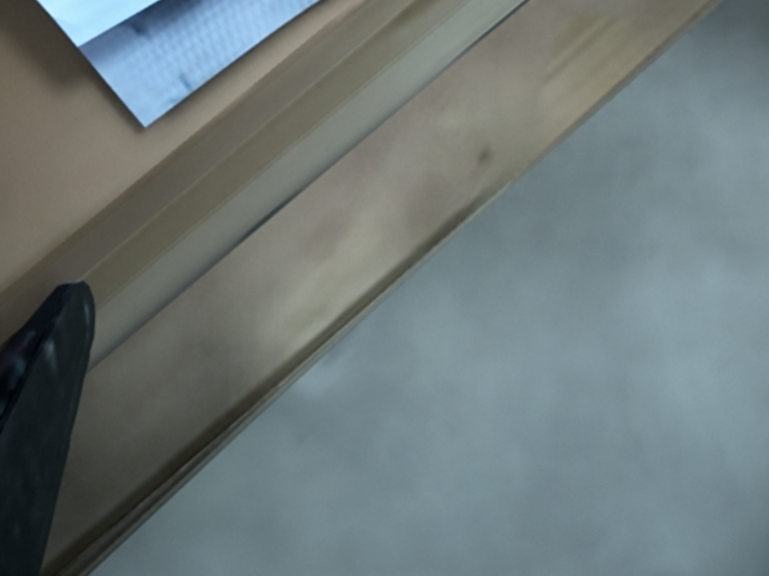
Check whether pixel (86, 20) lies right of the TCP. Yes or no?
no
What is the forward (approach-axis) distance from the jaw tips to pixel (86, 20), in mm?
19
